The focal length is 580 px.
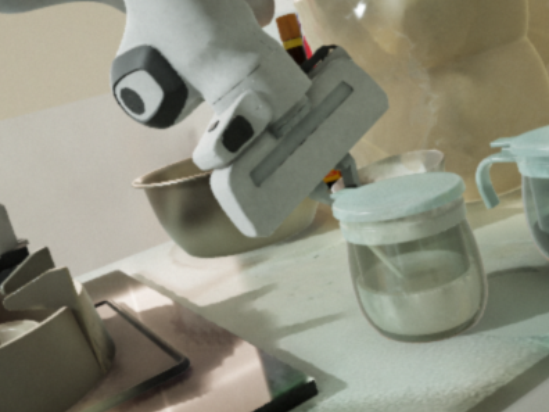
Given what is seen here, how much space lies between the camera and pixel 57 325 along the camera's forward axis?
39.2 centimetres

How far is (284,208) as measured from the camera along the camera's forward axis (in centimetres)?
53.1

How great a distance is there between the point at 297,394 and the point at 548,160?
0.232 m

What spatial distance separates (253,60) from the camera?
1.637 ft

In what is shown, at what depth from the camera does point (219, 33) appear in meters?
0.488

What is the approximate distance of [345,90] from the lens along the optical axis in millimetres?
569

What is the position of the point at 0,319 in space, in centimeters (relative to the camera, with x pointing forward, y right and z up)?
(51.1, -24.5, -10.2)

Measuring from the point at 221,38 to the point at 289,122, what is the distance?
3.83 inches

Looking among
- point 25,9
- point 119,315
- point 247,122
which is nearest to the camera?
point 247,122

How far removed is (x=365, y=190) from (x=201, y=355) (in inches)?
6.50

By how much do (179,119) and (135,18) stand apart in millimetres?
112

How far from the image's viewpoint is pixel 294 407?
34.8cm

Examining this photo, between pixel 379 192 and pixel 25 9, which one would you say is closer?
pixel 379 192

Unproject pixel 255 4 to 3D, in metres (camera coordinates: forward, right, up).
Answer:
(1.198, -0.039, 0.424)

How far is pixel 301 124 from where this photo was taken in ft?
1.793

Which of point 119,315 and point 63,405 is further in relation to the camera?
point 119,315

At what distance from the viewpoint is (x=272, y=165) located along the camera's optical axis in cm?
53.2
